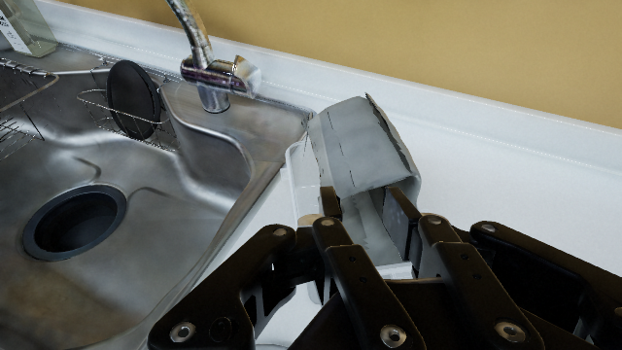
How far is the silver faucet lever handle at (242, 67) away from the surface at (496, 37) in cm? ~35.4 centimetres
Distance of the surface at (468, 179) relative to the surface at (128, 121) in cm? ~67.6 centimetres
Say the depth of the silver faucet lever handle at (242, 67). (in cm) ~42.9 centimetres
distance the surface at (478, 219) and the surface at (565, 193)
(in cm) ~14.8 centimetres
Check whether the distance from the camera to the surface at (128, 121) is below 100 centimetres. Write 1 for yes and 0 for no. 1
How far away from the viewer does the surface at (565, 193) sit in cm? ~43.1 centimetres
I need to know if the surface at (478, 219) is closer than 70 centimetres to the camera. Write 1 for yes and 0 for no. 1
Distance of the surface at (615, 288) from the lens in cm? ~8.4 centimetres
